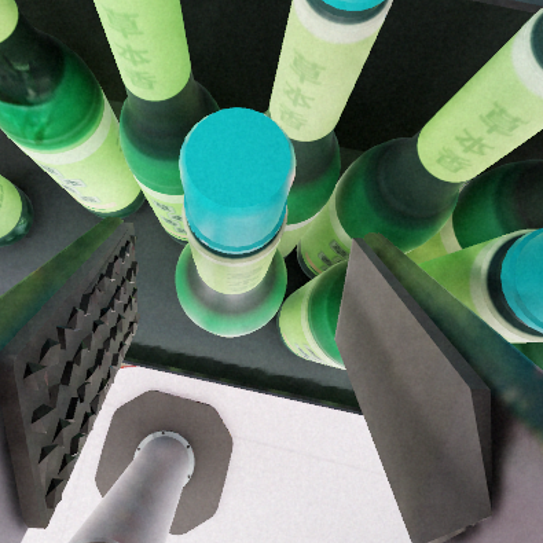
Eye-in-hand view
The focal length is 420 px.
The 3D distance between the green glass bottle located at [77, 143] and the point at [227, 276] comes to 5 inches.
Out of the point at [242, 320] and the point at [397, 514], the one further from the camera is the point at [397, 514].
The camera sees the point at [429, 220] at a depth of 7 inches.
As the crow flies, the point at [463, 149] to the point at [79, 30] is 7 inches.
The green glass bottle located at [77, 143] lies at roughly 7 inches from the camera.
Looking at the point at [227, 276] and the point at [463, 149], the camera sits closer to the point at [227, 276].
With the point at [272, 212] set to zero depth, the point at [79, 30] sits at 5 inches.
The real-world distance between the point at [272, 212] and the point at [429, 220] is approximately 5 inches.
